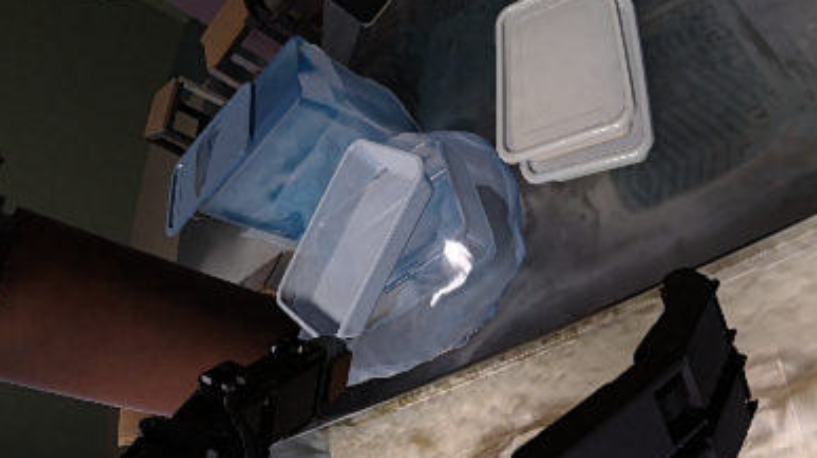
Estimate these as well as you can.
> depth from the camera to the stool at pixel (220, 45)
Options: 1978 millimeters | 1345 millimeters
1345 millimeters
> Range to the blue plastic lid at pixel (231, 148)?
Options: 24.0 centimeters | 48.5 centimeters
48.5 centimeters
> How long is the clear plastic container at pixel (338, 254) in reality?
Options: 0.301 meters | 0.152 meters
0.152 meters
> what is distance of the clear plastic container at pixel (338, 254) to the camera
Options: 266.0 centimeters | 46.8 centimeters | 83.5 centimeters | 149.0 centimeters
46.8 centimeters
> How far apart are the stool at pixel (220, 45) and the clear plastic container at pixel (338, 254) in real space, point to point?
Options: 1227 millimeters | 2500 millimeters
1227 millimeters
